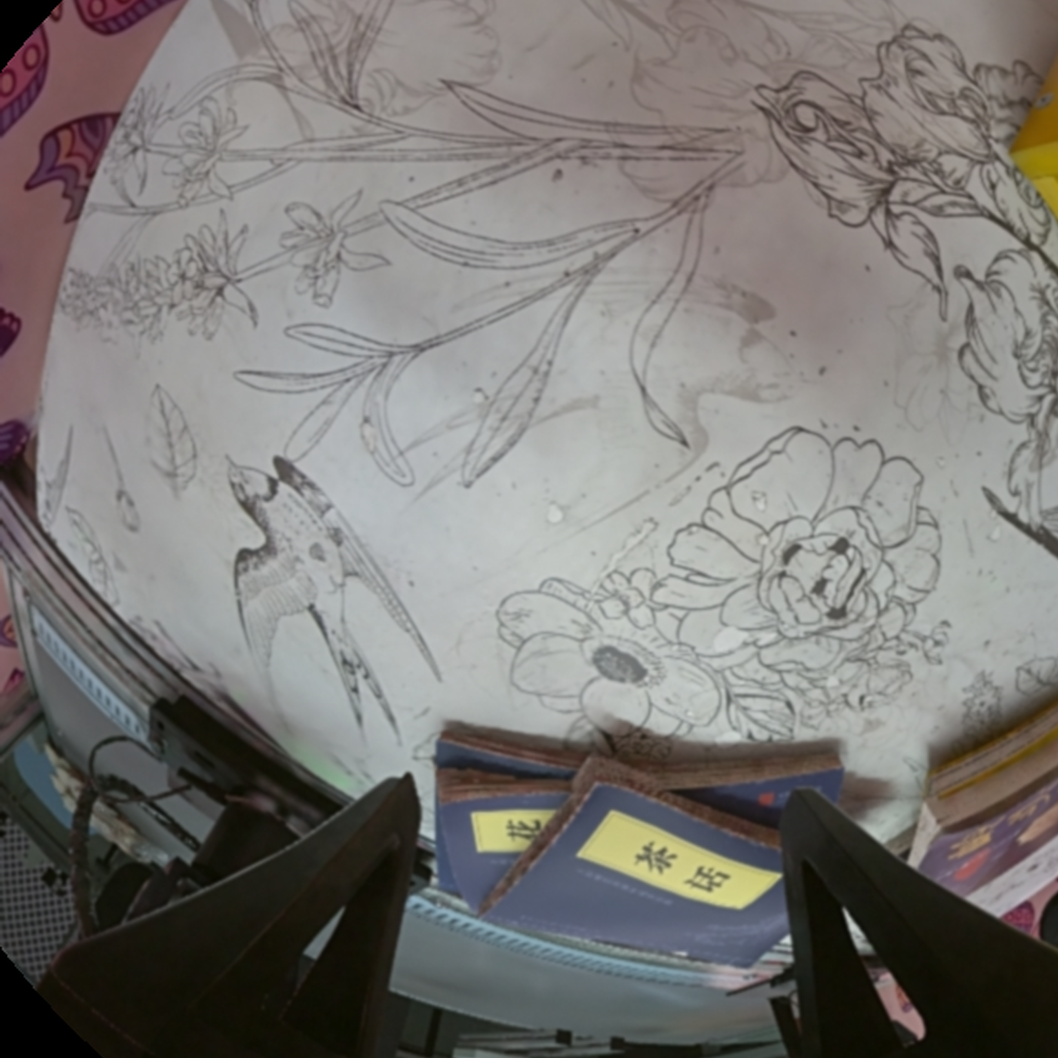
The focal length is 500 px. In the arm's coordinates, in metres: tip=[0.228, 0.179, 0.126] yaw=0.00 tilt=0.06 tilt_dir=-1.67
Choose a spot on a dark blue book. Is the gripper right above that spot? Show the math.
Dark blue book: at (503, 805)
Spot straight below the gripper: (609, 592)
Offset right in the picture ≈ -0.043 m
Offset up in the picture ≈ -0.097 m
Picture right, in the arm's axes = (cos(yaw), sin(yaw)) = (cos(0.00), sin(0.00)) = (1.000, 0.000)
Picture up, in the arm's axes = (-sin(yaw), cos(yaw)) = (0.000, 1.000)
Move = offset right × picture right + offset up × picture up = -0.043 × (1.000, 0.000) + (-0.097) × (0.000, 1.000) = (-0.043, -0.097) m
Goal = tip + move = (0.228, 0.179) + (-0.043, -0.097) = (0.185, 0.082) m
Distance to move = √((-0.043)² + (-0.097)²) = 0.106 m
Lined up (within 0.02 m)? 0.106 ≥ 0.02, so no
